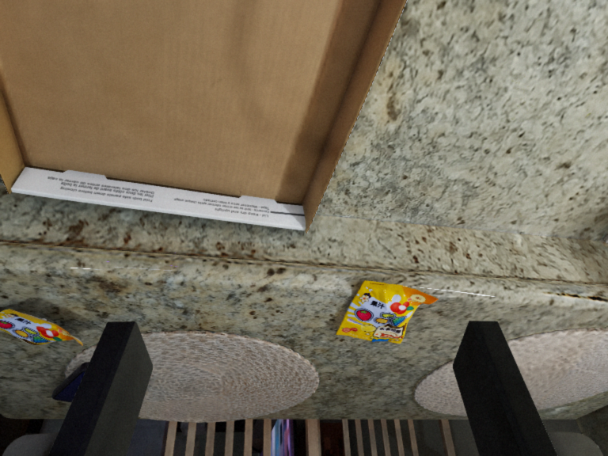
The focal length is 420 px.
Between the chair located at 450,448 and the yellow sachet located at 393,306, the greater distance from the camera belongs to the chair.
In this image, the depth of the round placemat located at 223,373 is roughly 62.9 centimeters.
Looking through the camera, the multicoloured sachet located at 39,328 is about 46.4 centimeters away.
